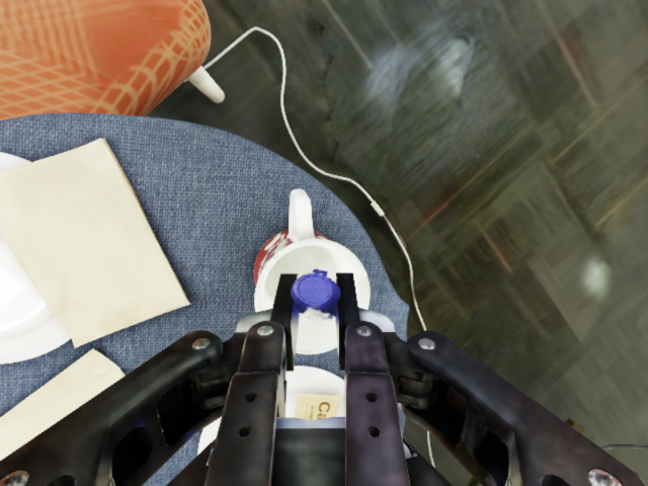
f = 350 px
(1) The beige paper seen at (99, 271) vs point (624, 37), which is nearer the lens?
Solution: The beige paper seen at (99, 271).
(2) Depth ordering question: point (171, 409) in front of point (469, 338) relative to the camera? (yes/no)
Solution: Yes.
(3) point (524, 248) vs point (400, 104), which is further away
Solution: Point (524, 248).
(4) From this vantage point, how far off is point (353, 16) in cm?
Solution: 101.5 centimetres.
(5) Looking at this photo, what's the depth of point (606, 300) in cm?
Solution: 135.3 centimetres.
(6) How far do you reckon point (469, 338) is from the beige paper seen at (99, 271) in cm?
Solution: 123.2 centimetres.
